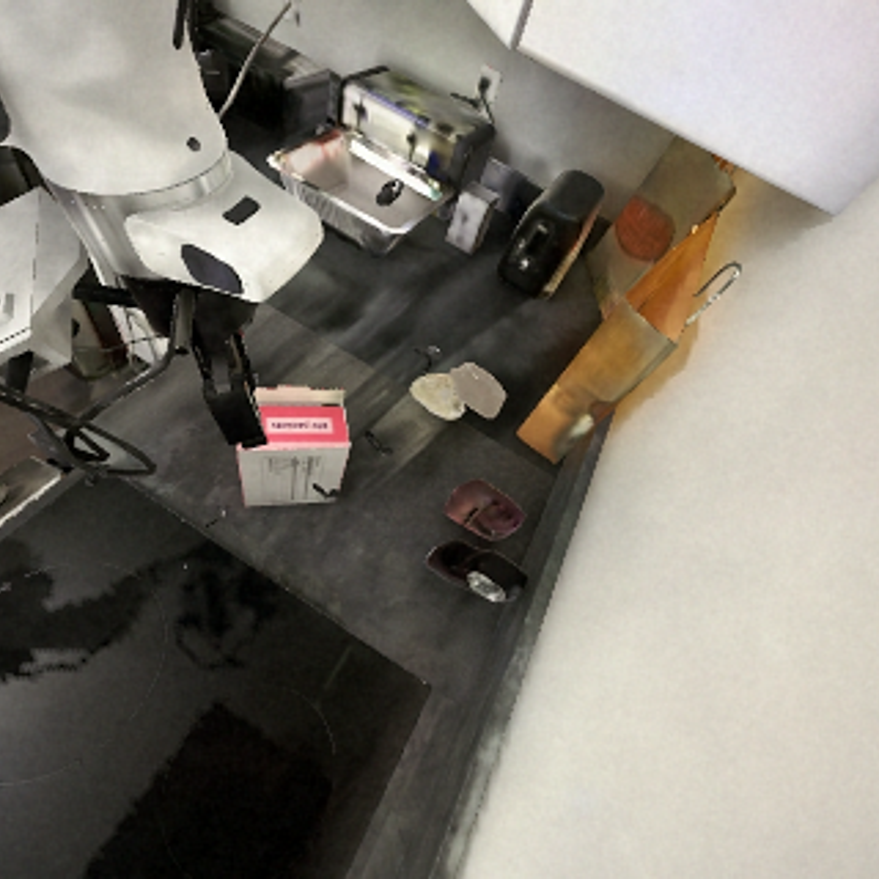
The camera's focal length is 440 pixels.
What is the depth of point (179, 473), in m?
0.605
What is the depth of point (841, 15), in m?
0.345
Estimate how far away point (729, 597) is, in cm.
27.5
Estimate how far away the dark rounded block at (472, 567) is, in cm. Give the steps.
Real size ≈ 12.7 cm
Endpoints: (431, 551), (524, 588)
Size in the image = √((524 − 431)² + (588 − 551)²) = 100 px
Depth = focal length × real size ÷ size in the image = 440 × 12.7 ÷ 100 = 55.9 cm
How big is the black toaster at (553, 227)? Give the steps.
Real size ≈ 31.0 cm
Endpoints: (518, 290), (585, 173)
Size in the image = √((585 − 518)² + (290 − 173)²) = 135 px
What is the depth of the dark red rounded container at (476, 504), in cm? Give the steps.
Real size ≈ 10.1 cm
Endpoints: (453, 489), (514, 529)
Size in the image = √((514 − 453)² + (529 − 489)²) = 73 px
Depth = focal length × real size ÷ size in the image = 440 × 10.1 ÷ 73 = 60.9 cm
